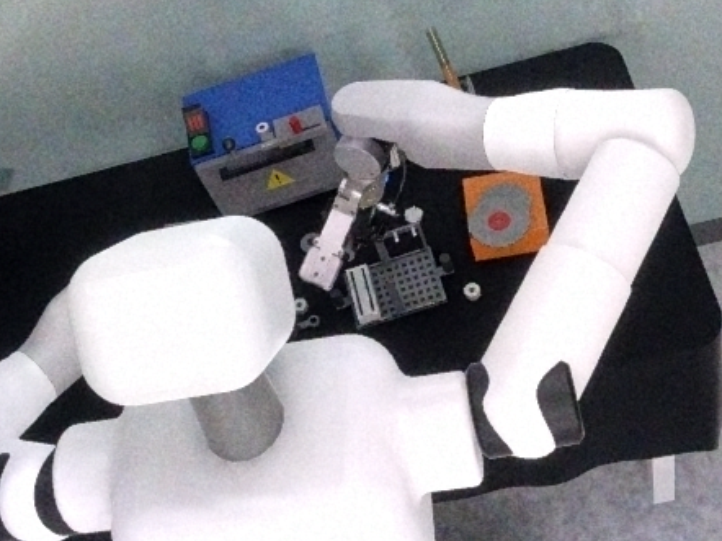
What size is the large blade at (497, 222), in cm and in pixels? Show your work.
Physical size: about 9.0 cm
Edges: (469, 222), (530, 222)
Size in pixels = 530 - 469 = 61 px
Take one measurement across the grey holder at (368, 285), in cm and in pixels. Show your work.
Physical size: about 18.7 cm
Edges: (330, 296), (449, 256)
Size in pixels = sqrt((449 - 330)^2 + (296 - 256)^2) = 126 px
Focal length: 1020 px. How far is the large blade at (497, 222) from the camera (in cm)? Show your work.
Depth = focal length * physical size / size in pixels = 1020 * 9.0 / 61 = 150.5 cm
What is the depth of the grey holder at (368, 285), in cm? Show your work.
Depth = focal length * physical size / size in pixels = 1020 * 18.7 / 126 = 151.4 cm
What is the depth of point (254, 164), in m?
1.568
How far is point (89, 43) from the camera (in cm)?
163.2
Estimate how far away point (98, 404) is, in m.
1.570
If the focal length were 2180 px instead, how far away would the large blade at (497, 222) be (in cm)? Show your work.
Depth = focal length * physical size / size in pixels = 2180 * 9.0 / 61 = 321.6 cm
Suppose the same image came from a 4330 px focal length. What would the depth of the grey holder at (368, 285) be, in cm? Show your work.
Depth = focal length * physical size / size in pixels = 4330 * 18.7 / 126 = 642.6 cm
